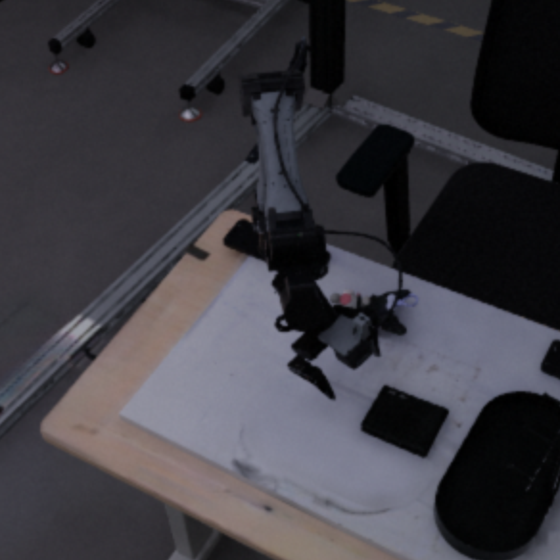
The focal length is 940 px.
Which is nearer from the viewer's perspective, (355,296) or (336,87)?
(355,296)

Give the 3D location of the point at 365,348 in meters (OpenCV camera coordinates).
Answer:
(0.122, 0.097, 1.340)

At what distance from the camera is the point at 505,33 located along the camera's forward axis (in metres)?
1.984

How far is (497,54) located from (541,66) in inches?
3.74

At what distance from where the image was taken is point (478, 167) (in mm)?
2185

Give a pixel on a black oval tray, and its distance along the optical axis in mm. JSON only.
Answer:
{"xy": [507, 503], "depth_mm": 1386}

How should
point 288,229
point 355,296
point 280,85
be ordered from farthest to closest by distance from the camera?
point 355,296, point 280,85, point 288,229

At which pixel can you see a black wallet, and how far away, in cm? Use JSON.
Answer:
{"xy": [403, 422], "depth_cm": 147.4}

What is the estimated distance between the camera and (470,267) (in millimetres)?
1975

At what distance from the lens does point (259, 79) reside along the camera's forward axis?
1432mm

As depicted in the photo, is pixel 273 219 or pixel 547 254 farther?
pixel 547 254

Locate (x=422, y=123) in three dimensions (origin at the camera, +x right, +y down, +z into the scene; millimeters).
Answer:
(442, -483, 2925)

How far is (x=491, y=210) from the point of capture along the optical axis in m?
2.088

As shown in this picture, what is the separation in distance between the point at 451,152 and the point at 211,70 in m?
0.818

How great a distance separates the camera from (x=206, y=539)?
1946 mm

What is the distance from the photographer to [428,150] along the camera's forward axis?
113.67 inches

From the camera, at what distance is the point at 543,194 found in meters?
2.115

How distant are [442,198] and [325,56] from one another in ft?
3.106

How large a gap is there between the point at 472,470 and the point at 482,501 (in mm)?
53
